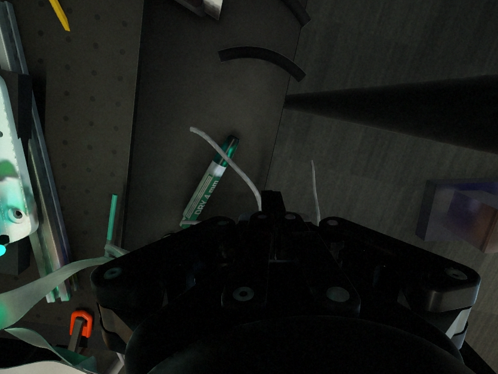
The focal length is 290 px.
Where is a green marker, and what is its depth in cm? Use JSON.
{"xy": [211, 179], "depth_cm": 31.7}
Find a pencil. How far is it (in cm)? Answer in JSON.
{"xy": [62, 16], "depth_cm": 26.9}
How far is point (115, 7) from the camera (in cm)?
27.1
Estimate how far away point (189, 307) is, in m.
0.08
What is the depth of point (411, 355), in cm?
3.8
